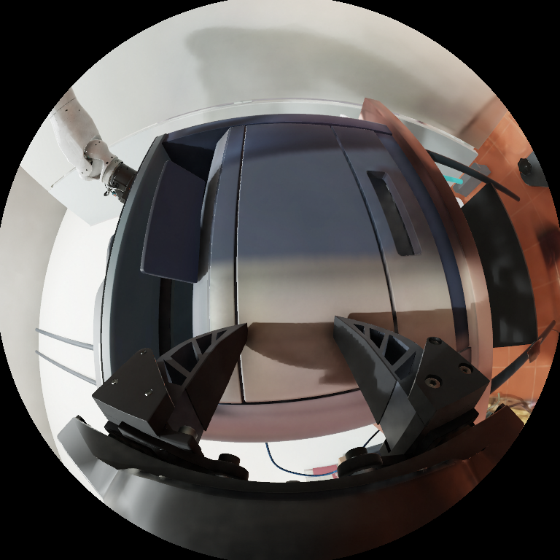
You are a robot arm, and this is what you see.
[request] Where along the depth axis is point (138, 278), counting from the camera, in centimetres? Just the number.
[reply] 17.6
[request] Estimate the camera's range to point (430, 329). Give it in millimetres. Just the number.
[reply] 120
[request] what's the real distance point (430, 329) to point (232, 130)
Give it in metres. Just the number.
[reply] 0.292
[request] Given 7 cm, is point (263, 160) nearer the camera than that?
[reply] No.
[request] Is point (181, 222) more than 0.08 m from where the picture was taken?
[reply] Yes.
